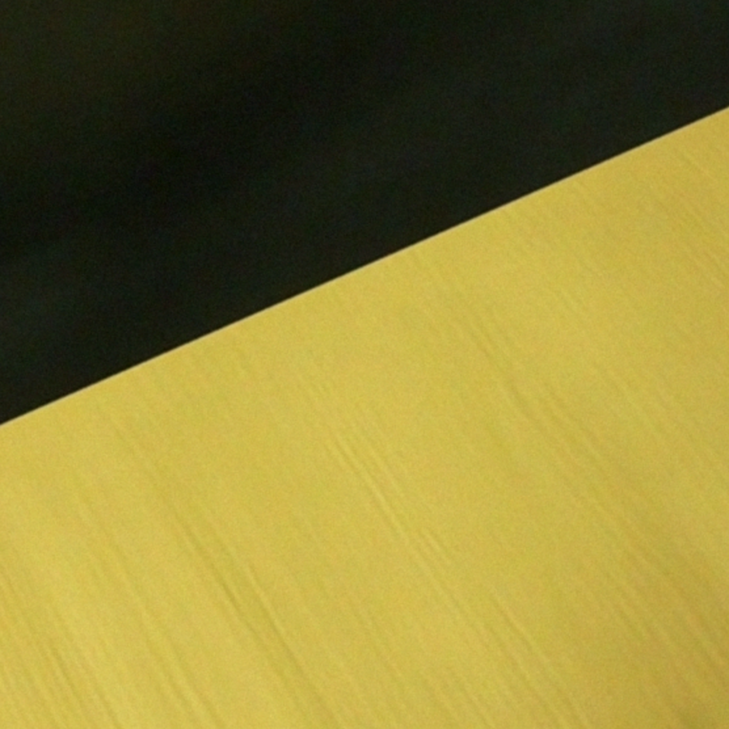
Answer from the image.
Q: Is it the spot at (679, 669) or the spot at (93, 357) that's farther from the camera?
A: spot at (93, 357)
Q: Need to know if the spot at (160, 683) is further from the camera than the spot at (210, 336). Return a boolean.
A: False
Q: how far is it the spot at (169, 509) to the spot at (679, 669)
In millimeters, please. Number only.
A: 162
Q: Please estimate how far the spot at (33, 509) lies from the spot at (93, 357). In millimeters, please. Number only.
A: 193
Q: What's the depth to the spot at (33, 509) in millimeters? Number only.
A: 491
Q: Roughly how far is the spot at (160, 683) from the spot at (622, 319) in the actual scene in millimeters? Number only.
A: 198
